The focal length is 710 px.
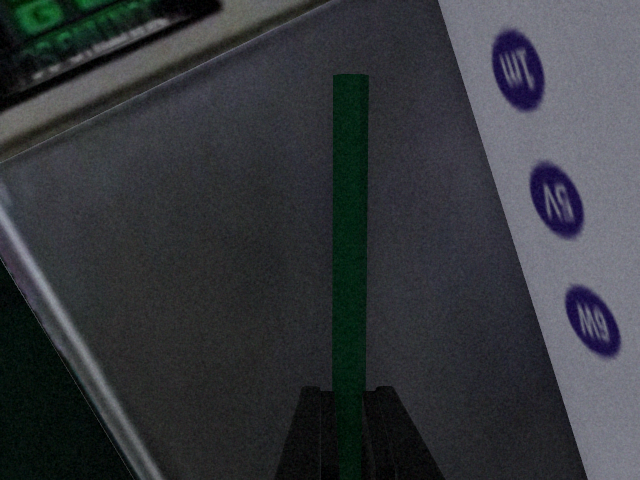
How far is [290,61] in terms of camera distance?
184mm

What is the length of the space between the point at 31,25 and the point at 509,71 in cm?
12.8

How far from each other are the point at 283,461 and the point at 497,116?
0.375 ft

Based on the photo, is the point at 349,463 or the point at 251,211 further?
the point at 251,211

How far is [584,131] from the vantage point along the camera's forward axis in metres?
0.159

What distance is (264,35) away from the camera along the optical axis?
7.20 inches

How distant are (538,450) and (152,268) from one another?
0.127 meters

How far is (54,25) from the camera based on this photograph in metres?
0.194

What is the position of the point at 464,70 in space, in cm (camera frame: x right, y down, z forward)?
(4.0, -4.6, 19.5)

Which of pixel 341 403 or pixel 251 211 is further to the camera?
pixel 251 211

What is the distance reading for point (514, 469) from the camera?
213 millimetres

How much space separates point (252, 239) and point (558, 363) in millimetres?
98

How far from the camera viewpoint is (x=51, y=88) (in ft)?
0.614

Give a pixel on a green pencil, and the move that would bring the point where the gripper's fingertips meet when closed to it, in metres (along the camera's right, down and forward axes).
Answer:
(352, 381), offset (0.001, -0.014, -0.005)

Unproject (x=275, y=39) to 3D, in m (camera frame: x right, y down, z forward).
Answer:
(-0.011, -0.051, 0.182)

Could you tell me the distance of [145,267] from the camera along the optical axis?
176 mm

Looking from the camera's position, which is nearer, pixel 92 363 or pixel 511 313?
pixel 92 363

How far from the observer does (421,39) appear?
0.194 m
